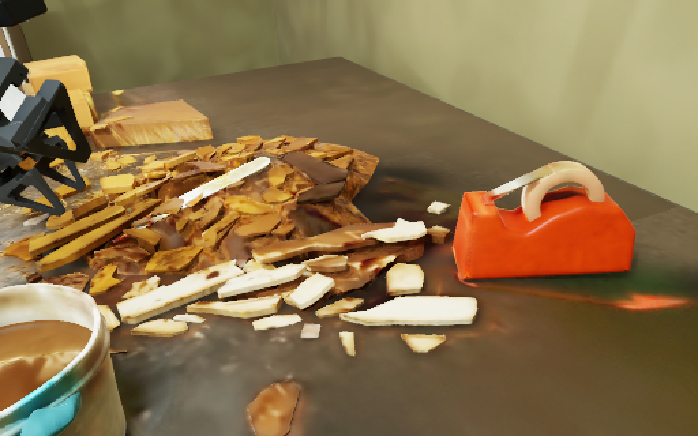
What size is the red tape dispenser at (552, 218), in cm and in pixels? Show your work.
True size: about 17.5 cm
Edges: (458, 223), (625, 215)
Apparent size = sqrt((625 - 458)^2 + (223 - 215)^2) = 167 px
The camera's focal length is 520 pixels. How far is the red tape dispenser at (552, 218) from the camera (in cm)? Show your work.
Distance from the camera = focal length * true size / apparent size = 520 * 17.5 / 167 = 54.5 cm
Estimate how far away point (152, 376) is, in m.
0.497
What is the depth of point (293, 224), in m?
0.671
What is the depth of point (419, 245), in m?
0.638
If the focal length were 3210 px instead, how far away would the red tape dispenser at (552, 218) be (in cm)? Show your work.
Distance from the camera = focal length * true size / apparent size = 3210 * 17.5 / 167 = 336.4 cm
